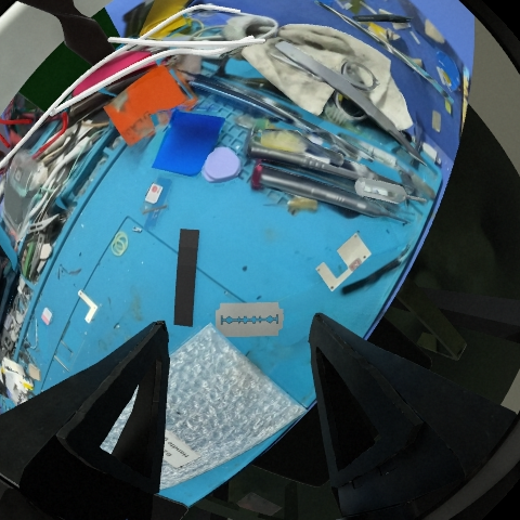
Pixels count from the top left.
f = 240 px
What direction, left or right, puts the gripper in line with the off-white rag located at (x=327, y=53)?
right

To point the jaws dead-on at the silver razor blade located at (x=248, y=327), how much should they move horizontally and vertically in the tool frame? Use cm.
right: 1 centimeter, down: 4 centimeters

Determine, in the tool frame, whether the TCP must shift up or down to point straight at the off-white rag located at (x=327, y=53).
up

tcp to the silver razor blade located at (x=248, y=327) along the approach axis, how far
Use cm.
~4 centimeters

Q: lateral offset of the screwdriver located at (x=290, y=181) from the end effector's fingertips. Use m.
right: 0.03 meters

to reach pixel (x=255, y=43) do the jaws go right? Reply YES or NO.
YES

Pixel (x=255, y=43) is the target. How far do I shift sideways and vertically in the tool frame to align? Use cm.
right: 1 centimeter, then up: 14 centimeters

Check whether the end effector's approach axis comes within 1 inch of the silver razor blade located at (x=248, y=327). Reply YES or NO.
NO

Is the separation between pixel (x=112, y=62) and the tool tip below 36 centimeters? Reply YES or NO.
YES

